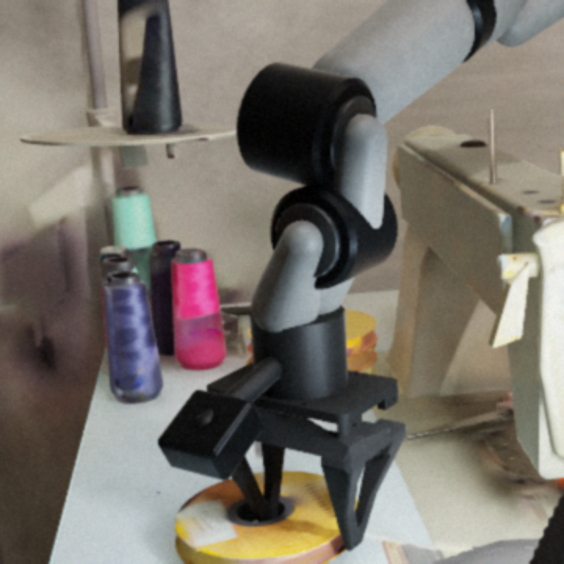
From the lens, the pink thread cone located at <188, 276> is about 1000 millimetres away.
The width of the purple-blue thread cone located at <138, 378> is 42 millimetres.
Looking through the camera, the large black thread cone located at <160, 79> is about 868 millimetres away.
At its longest, the pink thread cone located at <188, 276> measures roughly 118 millimetres.
Of the cream thread stand located at <107, 121> and the purple-blue thread cone located at <138, 378>, the more distant from the viewpoint is the cream thread stand.
